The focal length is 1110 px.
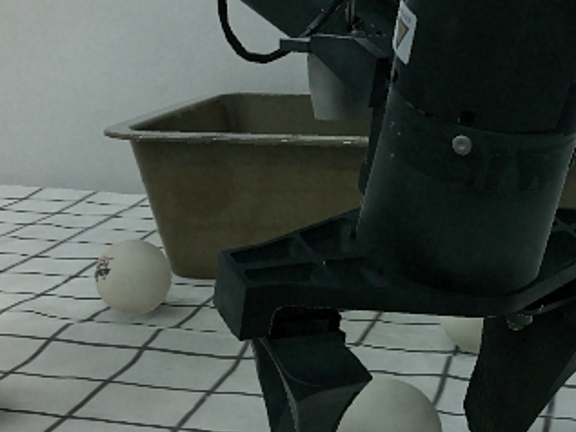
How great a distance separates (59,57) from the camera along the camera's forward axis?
36.18 inches

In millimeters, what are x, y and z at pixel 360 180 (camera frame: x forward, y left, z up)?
(360, -24, 11)

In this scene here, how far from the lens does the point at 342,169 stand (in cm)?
60.5

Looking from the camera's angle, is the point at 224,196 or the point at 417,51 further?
the point at 224,196

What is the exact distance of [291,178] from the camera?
24.19 inches

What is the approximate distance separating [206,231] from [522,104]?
37.4 centimetres

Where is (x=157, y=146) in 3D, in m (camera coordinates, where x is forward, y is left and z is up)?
(0.626, 0.073, 0.039)

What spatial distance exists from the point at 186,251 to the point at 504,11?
1.311ft

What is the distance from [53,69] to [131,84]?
2.84 inches

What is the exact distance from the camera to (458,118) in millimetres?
290

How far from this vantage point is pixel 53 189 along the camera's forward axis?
0.918m

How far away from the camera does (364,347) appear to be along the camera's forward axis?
0.536 meters

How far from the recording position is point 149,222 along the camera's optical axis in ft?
2.666

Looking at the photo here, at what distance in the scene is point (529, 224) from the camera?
308mm

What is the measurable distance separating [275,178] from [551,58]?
34.5 centimetres
